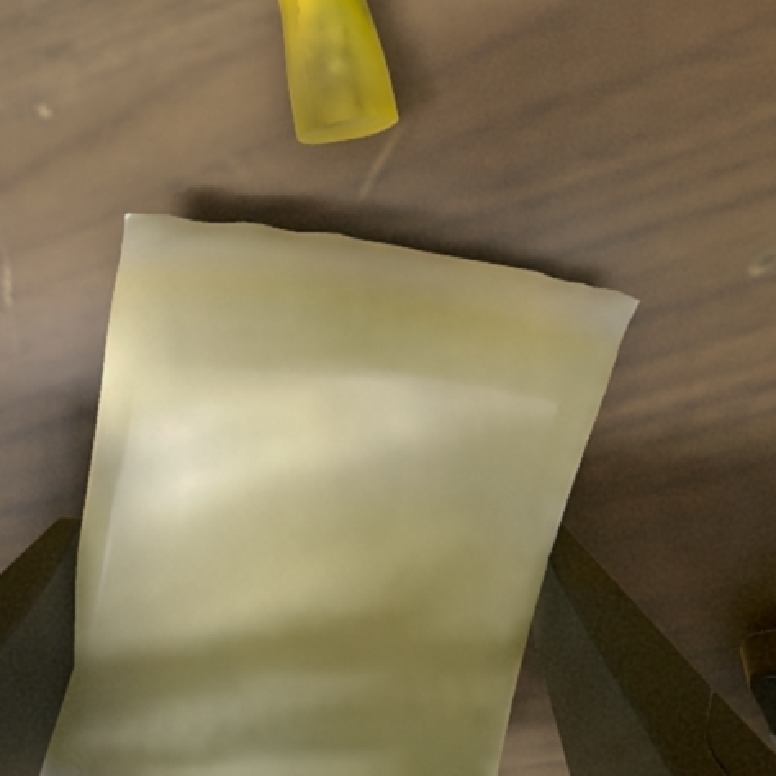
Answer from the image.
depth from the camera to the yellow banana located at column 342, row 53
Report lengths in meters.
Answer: 0.087
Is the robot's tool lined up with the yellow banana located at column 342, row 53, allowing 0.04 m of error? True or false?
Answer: False.
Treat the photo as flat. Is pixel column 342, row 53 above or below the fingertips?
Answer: Above.
